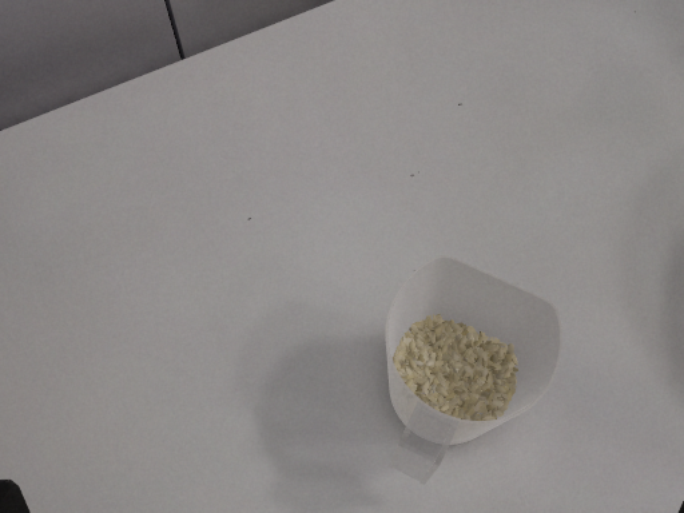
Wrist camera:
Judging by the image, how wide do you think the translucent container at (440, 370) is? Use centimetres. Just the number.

6.7

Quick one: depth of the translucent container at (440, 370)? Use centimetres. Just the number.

32.1

